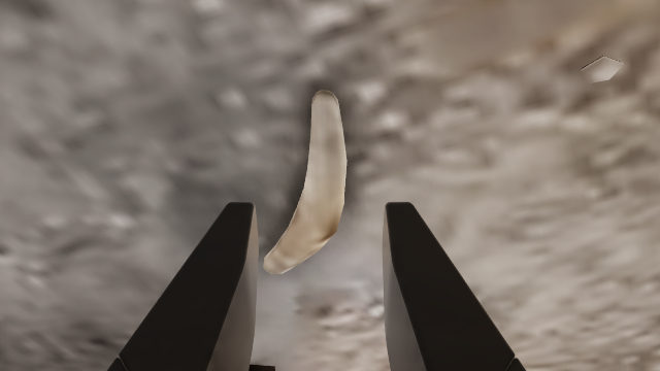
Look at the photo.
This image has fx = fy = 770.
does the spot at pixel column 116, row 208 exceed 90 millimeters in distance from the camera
yes
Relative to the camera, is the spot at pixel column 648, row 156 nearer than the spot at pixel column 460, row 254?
yes
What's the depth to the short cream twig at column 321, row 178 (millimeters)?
about 129 millimeters
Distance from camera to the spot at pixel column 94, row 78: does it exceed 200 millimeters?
no
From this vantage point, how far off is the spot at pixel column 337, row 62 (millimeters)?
about 117 millimeters
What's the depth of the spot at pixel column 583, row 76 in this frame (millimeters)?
about 118 millimeters
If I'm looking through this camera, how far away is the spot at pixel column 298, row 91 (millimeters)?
about 122 millimeters
